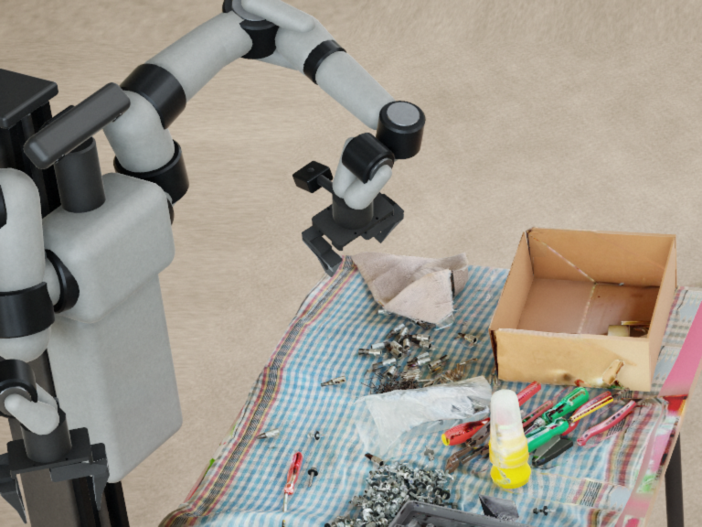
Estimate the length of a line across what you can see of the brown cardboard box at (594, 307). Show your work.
Actual span ≈ 24.3 cm
Edges: (498, 301), (669, 313)
Apparent span = √((669 - 498)² + (313 - 301)²) = 171 px
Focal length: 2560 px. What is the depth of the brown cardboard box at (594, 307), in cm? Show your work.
Distance = focal length × actual span / apparent span = 2560 × 24.3 / 171 = 363.8 cm
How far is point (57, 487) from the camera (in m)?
3.701
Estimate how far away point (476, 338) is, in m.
3.664
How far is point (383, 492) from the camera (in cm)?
335.6
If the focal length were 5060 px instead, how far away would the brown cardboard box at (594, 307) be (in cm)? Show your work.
Distance = focal length × actual span / apparent span = 5060 × 24.3 / 171 = 719.1 cm
